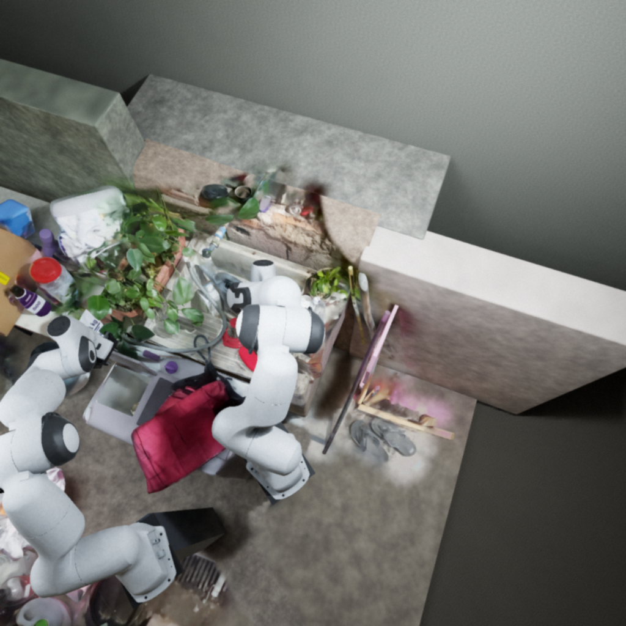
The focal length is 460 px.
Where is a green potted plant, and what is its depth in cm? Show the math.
Position in the image: (131, 274)
Edges: (91, 314), (190, 248)
Size in pixels = sqrt((190 - 91)**2 + (314 - 248)**2) = 119 px
Actual size ~ 39.8 cm
Distance = focal length * actual size / size in pixels = 460 * 39.8 / 119 = 153.8 cm
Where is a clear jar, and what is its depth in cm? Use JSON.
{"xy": [61, 294], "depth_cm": 189.9}
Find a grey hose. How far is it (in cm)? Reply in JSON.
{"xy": [200, 348], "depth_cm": 169.5}
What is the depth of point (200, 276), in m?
2.01
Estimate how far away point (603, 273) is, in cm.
201.8
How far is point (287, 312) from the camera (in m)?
1.10
